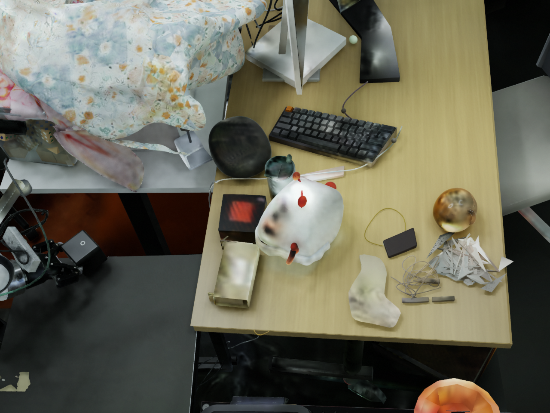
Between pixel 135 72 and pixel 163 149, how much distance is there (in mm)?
233

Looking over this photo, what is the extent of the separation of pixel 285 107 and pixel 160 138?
390 mm

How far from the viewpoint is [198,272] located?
1814mm

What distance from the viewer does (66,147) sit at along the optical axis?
6.365 feet

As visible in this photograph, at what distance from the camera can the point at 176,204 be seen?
9.400 feet

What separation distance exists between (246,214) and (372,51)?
0.723 meters

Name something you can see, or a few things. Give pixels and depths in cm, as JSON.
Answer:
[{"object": "black keyboard", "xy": [363, 135], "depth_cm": 196.0}, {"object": "beige rectangular box", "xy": [242, 281], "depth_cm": 170.8}, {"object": "black oval pouch", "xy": [238, 137], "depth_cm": 194.0}, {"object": "white dome", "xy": [310, 232], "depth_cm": 166.4}]

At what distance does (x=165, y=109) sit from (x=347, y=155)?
521mm

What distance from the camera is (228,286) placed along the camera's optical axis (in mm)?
1704

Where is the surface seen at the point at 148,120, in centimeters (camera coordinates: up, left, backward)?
(22.3, 32.9, -179.9)

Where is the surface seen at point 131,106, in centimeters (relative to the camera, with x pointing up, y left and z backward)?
(25.8, 37.0, -177.9)

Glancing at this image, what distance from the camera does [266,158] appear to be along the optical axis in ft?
6.273

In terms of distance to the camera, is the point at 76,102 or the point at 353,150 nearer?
the point at 76,102

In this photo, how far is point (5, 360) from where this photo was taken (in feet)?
5.629

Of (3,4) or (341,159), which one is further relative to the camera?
(341,159)

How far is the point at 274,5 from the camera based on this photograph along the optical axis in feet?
7.587

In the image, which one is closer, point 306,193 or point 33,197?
point 306,193

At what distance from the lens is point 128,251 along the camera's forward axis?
275.7 cm
